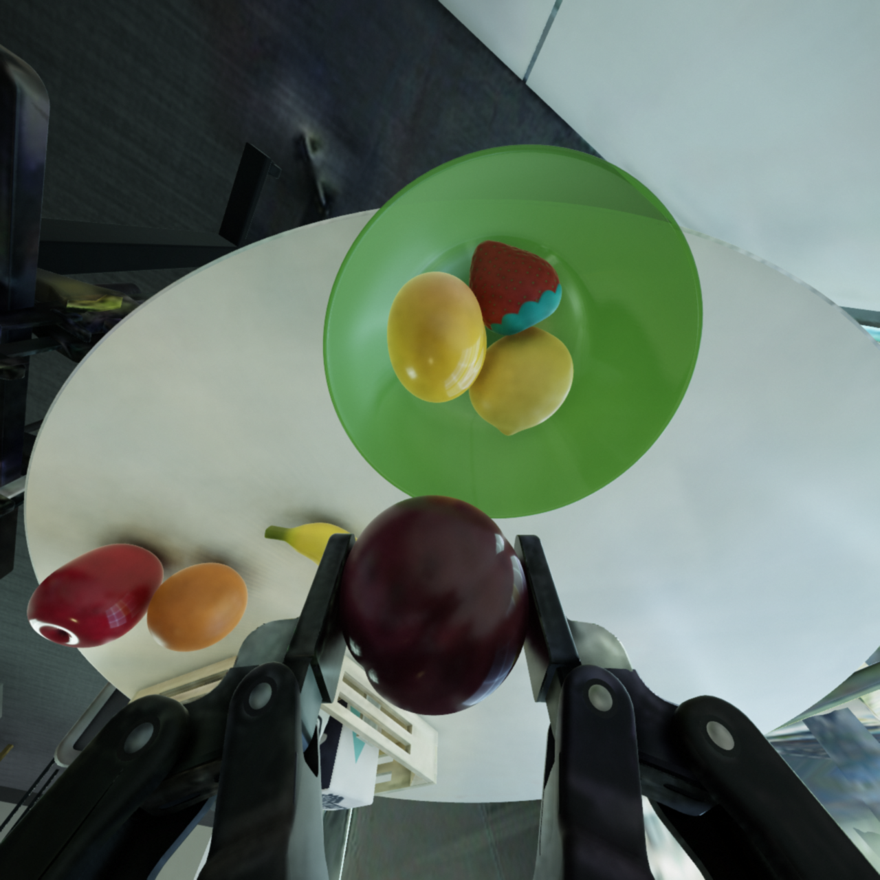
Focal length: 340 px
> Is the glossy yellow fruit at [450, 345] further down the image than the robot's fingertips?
No.
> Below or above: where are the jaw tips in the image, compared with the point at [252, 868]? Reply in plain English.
In the image, the jaw tips are above the point at [252, 868].
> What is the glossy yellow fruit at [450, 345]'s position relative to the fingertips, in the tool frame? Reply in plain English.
In the end effector's own frame, reaching the glossy yellow fruit at [450, 345] takes a move of 7 mm to the right, 47 mm up and 73 mm forward.
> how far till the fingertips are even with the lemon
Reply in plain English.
The along-axis distance from the fingertips to the lemon works out to 90 mm.
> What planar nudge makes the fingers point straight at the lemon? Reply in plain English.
In the wrist camera view, aligning the jaws with the lemon takes a move of 55 mm to the right and 32 mm up.
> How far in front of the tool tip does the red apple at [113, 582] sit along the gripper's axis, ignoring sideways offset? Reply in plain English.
Looking down the gripper's axis, the fingertips are behind the red apple by 96 mm.
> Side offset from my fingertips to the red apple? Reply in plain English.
The sideways correction needed to align the end effector with the red apple is 262 mm to the left.
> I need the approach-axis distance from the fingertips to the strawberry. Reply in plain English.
The along-axis distance from the fingertips to the strawberry works out to 96 mm.
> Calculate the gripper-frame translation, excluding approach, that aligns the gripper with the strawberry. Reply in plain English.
The end effector points straight at the strawberry after shifting 39 mm to the right and 67 mm up.
